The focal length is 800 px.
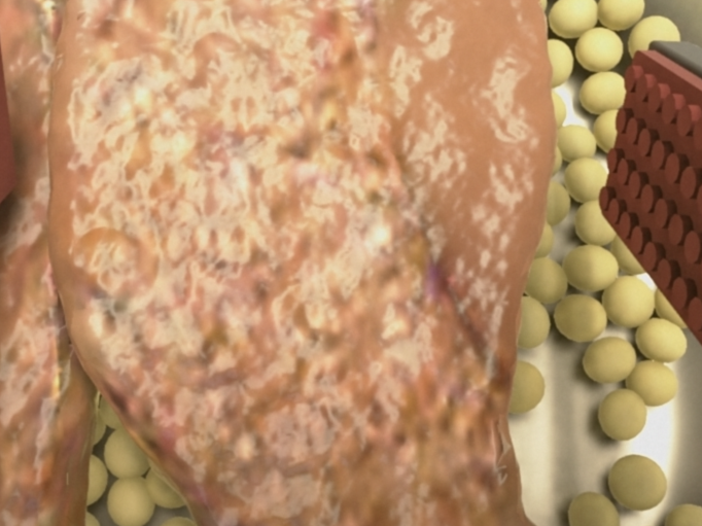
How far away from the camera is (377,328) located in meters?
0.103

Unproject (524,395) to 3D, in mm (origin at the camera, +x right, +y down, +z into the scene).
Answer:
(25, 19, 117)

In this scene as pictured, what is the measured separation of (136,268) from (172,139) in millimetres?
17

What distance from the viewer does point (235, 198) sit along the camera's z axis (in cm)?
10.1

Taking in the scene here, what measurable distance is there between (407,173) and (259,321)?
28 mm

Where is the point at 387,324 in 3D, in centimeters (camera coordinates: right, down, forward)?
(0.5, 0.8, 10.3)

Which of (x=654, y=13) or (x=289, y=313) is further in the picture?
(x=654, y=13)

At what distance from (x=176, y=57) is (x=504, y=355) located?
0.058m

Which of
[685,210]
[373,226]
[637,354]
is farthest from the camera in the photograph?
[637,354]

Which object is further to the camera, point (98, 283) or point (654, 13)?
point (654, 13)

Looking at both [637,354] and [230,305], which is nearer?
[230,305]

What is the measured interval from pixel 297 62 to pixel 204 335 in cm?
3.8

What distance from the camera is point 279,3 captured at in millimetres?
107

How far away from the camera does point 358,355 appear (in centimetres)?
10.2

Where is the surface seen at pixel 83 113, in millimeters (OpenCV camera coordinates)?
(-34, -19, 99)

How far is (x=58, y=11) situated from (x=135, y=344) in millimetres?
52

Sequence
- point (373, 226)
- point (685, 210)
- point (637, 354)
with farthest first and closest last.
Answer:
point (637, 354) > point (373, 226) > point (685, 210)

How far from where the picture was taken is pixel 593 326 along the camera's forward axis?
0.390ft

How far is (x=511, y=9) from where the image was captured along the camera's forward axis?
113mm

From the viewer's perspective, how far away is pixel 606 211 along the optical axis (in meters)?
0.102

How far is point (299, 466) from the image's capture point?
0.099 metres

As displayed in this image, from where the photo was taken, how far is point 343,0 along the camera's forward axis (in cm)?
10.9
